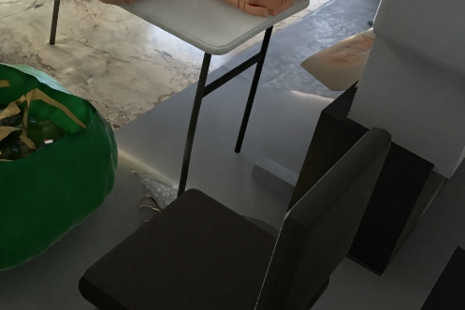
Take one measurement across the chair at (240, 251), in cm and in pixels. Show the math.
Real size: about 65.1 cm
Endpoints: (90, 302), (364, 210)
Size in pixels = sqrt((364 - 90)^2 + (302 - 210)^2) = 289 px
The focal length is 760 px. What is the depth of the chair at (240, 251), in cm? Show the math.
Depth = focal length * real size / size in pixels = 760 * 65.1 / 289 = 171.2 cm
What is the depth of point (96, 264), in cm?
177.5
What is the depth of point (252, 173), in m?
3.046
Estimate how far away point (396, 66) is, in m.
2.426
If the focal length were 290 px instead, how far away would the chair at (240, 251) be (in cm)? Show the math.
Depth = focal length * real size / size in pixels = 290 * 65.1 / 289 = 65.3 cm
